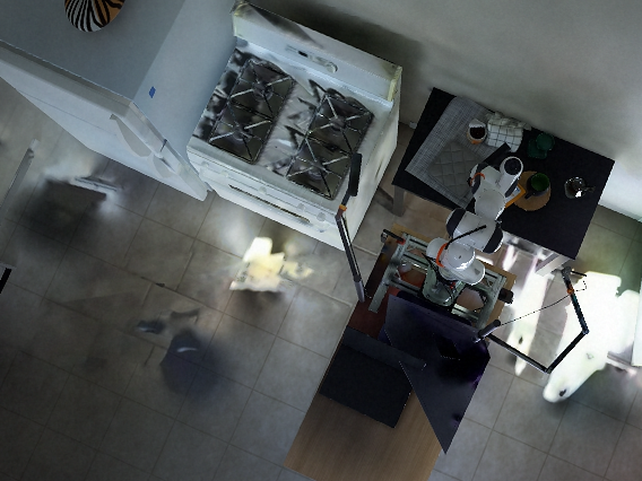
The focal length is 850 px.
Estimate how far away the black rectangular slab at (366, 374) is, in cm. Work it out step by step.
True span ≈ 36.5 cm
Edge pixels: (334, 360), (409, 394)
Apparent span = √((409 − 334)² + (394 − 360)²) = 82 px
Depth = focal length × true span / apparent span = 850 × 36.5 / 82 = 378.4 cm
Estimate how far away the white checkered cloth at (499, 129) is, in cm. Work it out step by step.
True span ≈ 16.9 cm
Edge pixels: (487, 125), (521, 139)
Apparent span = √((521 − 487)² + (139 − 125)²) = 37 px
Depth = focal length × true span / apparent span = 850 × 16.9 / 37 = 388.2 cm
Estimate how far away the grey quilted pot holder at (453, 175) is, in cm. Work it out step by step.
True span ≈ 20.9 cm
Edge pixels: (446, 188), (473, 152)
Apparent span = √((473 − 446)² + (188 − 152)²) = 45 px
Depth = focal length × true span / apparent span = 850 × 20.9 / 45 = 394.8 cm
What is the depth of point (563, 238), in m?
3.833
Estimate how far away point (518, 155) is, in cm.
388.8
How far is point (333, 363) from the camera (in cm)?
377.6
